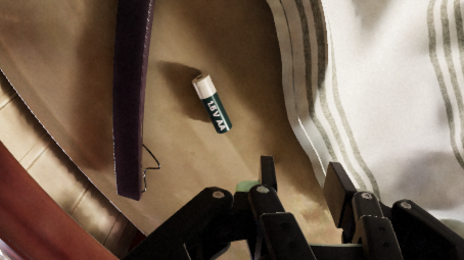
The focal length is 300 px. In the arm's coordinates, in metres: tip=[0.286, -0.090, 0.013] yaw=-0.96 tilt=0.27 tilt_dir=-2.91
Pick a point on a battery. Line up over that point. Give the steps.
Battery: pixel (206, 91)
Going straight down, the gripper lands at: (298, 123)
Offset right in the image ≈ -0.070 m
Offset up in the image ≈ 0.011 m
Image right, in the arm's axes = (cos(yaw), sin(yaw)) = (cos(-0.96), sin(-0.96)) = (0.574, -0.819)
Image up, in the arm's axes = (-sin(yaw), cos(yaw)) = (0.819, 0.574)
Move = offset right * image right + offset up * image up = -0.070 * (0.574, -0.819) + 0.011 * (0.819, 0.574) = (-0.031, 0.064) m
Target = tip + move = (0.286, -0.090) + (-0.031, 0.064) = (0.255, -0.026) m
Distance to move = sqrt((-0.031)^2 + 0.064^2) = 0.071 m
Lined up to begin with (within 0.02 m)? 0.071 >= 0.02, so no
